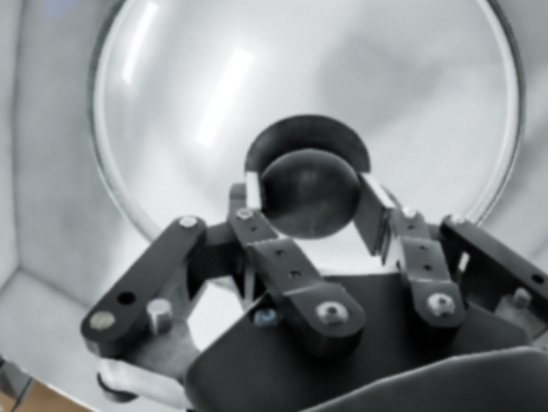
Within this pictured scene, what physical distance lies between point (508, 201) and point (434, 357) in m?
0.222

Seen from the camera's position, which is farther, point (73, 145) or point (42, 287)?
point (42, 287)

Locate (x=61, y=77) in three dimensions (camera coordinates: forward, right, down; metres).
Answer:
(0.238, -0.156, -0.094)

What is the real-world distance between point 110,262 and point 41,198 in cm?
9.9

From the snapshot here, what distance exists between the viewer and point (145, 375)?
7.4 cm

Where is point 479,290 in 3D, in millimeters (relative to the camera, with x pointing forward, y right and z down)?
(113, 69, 29)

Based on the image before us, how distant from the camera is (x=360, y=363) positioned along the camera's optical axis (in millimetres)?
74

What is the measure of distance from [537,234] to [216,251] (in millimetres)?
273

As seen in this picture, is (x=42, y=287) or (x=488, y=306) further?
(x=42, y=287)

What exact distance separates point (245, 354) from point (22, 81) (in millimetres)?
288

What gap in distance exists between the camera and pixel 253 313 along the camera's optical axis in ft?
0.297

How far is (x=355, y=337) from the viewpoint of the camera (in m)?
0.071

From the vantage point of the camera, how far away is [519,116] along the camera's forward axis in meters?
0.172

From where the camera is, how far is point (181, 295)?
106mm

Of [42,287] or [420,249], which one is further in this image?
[42,287]

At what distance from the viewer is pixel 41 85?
24.5 centimetres

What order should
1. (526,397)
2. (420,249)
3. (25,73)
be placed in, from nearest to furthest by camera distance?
(526,397) < (420,249) < (25,73)

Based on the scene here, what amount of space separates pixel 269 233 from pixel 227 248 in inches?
0.58

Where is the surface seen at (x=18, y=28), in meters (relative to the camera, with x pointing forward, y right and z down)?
(0.214, -0.189, -0.130)

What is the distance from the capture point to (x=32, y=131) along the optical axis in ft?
0.905

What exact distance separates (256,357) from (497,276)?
8.0 centimetres

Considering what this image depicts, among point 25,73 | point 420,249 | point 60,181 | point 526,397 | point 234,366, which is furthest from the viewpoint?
point 60,181

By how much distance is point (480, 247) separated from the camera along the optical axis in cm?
11.2
